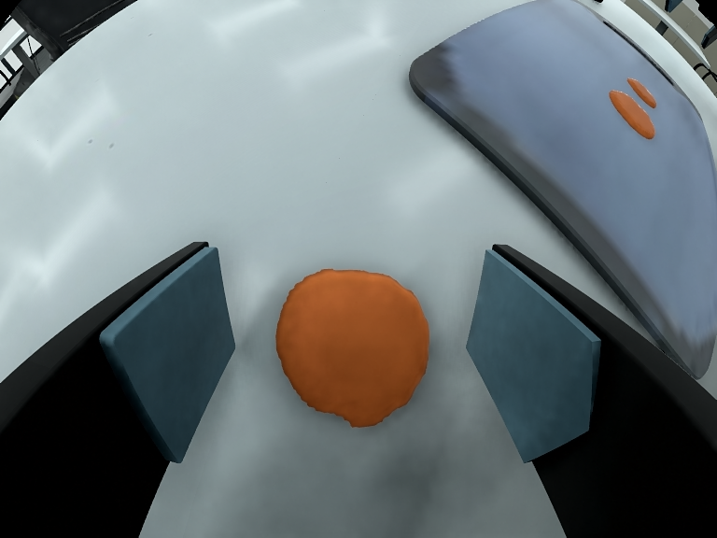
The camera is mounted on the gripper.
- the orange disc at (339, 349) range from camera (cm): 7.9
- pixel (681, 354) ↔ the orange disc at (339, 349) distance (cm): 15.9
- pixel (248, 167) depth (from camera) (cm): 10.0
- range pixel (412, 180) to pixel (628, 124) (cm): 16.0
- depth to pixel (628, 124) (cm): 11.3
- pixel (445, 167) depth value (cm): 10.2
